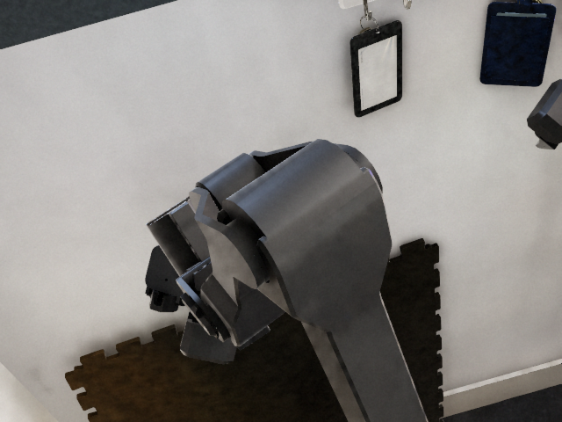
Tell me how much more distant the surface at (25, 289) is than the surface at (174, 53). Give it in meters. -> 0.210 metres
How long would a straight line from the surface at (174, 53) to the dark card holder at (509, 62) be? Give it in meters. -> 0.395 metres
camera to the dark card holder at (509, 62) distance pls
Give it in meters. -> 0.783 metres
